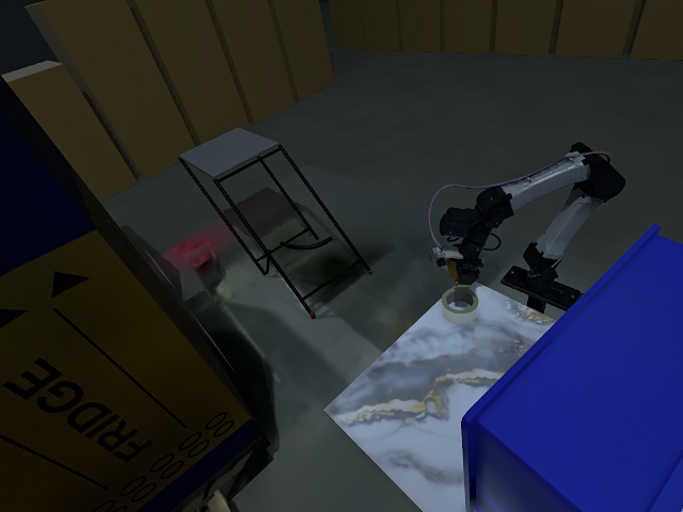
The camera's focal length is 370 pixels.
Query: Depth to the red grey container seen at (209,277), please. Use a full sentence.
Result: The red grey container seen at (209,277) appears at a camera distance of 2.308 metres.
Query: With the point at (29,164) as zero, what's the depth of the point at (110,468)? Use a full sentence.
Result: How much farther the point at (110,468) is than the point at (29,164) from the camera: 0.393 metres.
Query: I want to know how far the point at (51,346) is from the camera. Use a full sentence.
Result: From the viewpoint of this photo, the point at (51,346) is 0.861 metres away.
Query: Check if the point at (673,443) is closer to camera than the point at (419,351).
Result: yep
